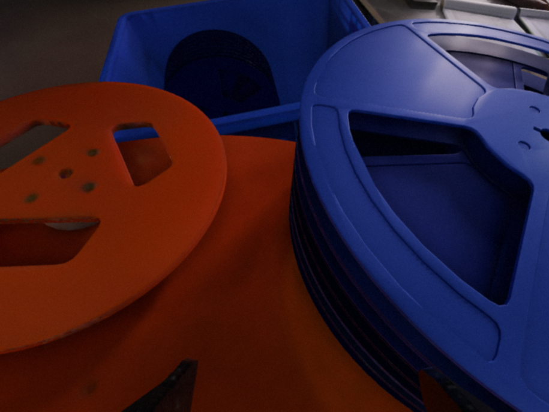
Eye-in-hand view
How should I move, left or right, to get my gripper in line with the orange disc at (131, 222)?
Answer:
Left.
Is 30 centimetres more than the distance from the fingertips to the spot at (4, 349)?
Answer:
Yes.
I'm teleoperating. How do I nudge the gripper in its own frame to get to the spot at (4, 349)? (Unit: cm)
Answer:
Left 19 centimetres, then down 5 centimetres, then forward 10 centimetres.
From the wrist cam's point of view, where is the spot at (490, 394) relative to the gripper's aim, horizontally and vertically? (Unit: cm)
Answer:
Right 7 centimetres, then down 3 centimetres.
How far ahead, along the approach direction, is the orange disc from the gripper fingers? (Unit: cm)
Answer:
About 15 centimetres.
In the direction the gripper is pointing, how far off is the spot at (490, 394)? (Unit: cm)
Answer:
About 3 centimetres.
